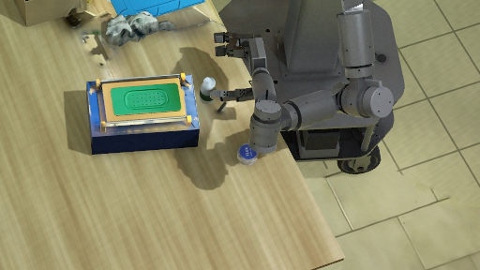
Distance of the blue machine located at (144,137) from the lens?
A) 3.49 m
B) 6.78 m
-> A)
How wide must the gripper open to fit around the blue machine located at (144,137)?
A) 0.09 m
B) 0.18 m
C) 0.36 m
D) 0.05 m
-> B)
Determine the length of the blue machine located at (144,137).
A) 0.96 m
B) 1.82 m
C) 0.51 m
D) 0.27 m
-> D)
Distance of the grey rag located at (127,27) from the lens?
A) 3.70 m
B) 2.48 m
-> A)
